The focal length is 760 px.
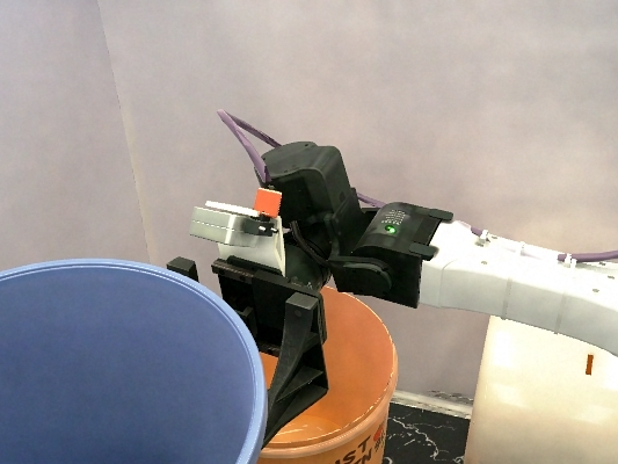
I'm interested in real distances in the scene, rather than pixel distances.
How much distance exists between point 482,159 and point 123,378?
48.7 centimetres

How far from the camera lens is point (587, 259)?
581 millimetres

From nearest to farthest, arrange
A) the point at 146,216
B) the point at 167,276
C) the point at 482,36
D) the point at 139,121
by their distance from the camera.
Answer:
the point at 167,276
the point at 482,36
the point at 139,121
the point at 146,216

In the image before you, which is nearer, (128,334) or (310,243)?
(128,334)

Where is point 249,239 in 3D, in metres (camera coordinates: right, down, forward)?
(-0.045, 0.006, 0.575)

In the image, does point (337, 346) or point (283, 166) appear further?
point (337, 346)

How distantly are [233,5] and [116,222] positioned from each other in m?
0.365

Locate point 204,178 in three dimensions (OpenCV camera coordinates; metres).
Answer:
(-0.137, -0.071, 1.002)

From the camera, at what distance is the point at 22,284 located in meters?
0.503

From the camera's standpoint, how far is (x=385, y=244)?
0.615 m

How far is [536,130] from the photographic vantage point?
81.8 cm

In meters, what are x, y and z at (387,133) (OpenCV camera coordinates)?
(0.090, -0.111, 0.864)

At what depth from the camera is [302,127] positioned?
0.892 metres

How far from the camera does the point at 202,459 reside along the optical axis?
22.61 inches

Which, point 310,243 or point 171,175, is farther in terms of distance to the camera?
point 171,175

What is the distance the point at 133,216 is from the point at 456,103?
1.646 feet

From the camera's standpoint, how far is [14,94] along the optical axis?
0.794 m

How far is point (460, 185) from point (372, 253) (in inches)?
12.01

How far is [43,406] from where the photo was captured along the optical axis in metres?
0.557

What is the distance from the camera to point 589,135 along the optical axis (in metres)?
0.808

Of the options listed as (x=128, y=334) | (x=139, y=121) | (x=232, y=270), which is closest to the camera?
(x=128, y=334)

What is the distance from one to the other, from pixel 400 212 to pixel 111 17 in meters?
0.478

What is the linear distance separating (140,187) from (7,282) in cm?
58.4
